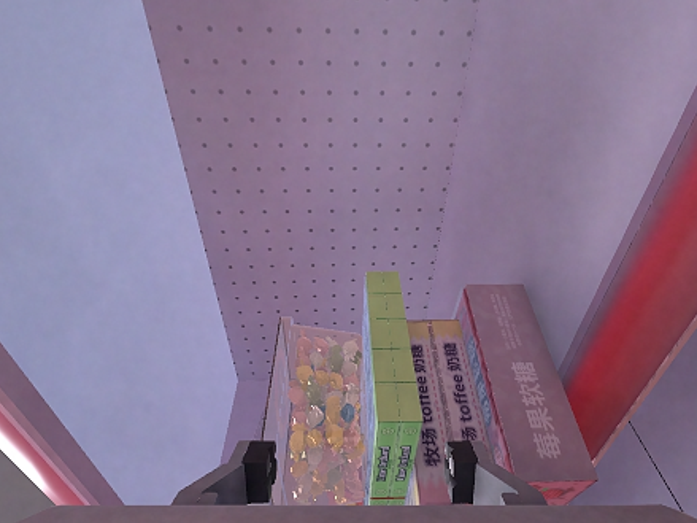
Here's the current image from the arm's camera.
Depth of the red candy box seen at 521,420 from the viewer? In cm, please. Leave out the unit. Answer: 20.6
Give me the range from the camera to pixel 500,511. In cm, please. Leave out the unit. Answer: 11.7
Give me the range from the camera to the green gum box seen at 394,461. In cm, please. Leave out the unit. Answer: 20.2
Which object, pixel 262,511 or pixel 243,479, has more distance to the camera? Answer: pixel 243,479
Check whether pixel 402,425 lies at a greater depth than pixel 427,426. Return a boolean. Answer: false
More than 30 cm between the camera and pixel 634,511? Return a boolean. Answer: false
How distant is the red candy box seen at 521,420 from pixel 402,425? In cm, please. Leave out the unit. Answer: 6.8
Tell me the distance from the viewpoint to pixel 381,463. In cm, please. Leave out the unit. Answer: 20.2
